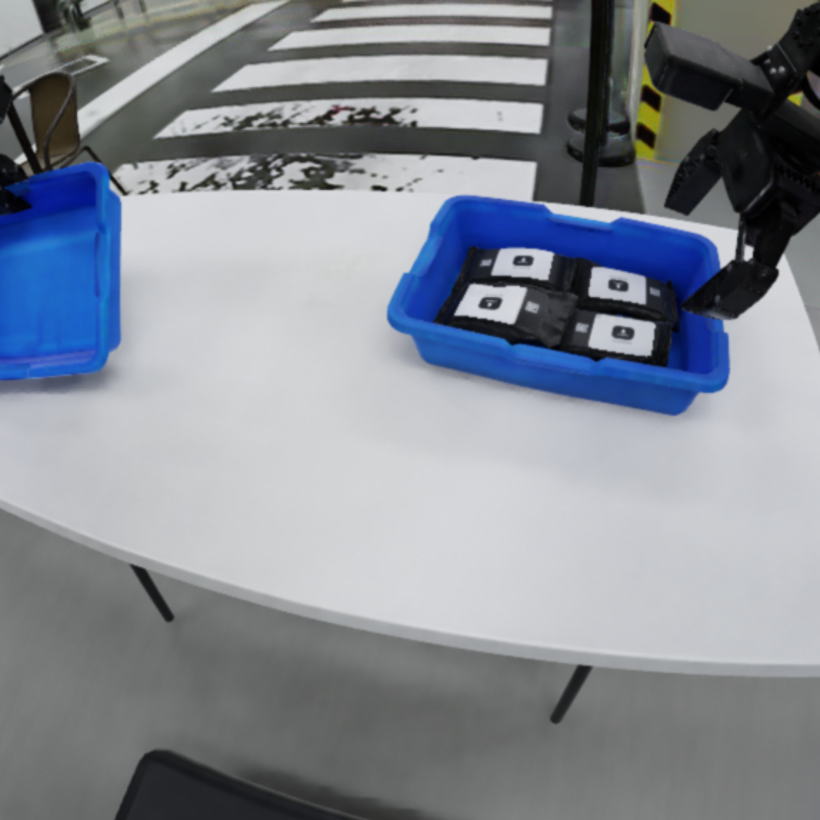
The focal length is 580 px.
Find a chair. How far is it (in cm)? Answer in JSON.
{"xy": [49, 133], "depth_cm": 189.3}
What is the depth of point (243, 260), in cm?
74.7
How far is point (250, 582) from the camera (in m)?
0.453
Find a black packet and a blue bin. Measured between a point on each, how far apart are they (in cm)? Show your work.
Black packet: at (523, 267), depth ≈ 60.5 cm
Blue bin: at (60, 286), depth ≈ 64.5 cm
Offset across the image ≈ 56.1 cm
Depth offset = 64.5 - 60.5 = 4.0 cm
Distance = √(offset across the image² + depth offset²) = √(56.1² + 4.0²) = 56.2 cm
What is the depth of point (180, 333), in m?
0.666
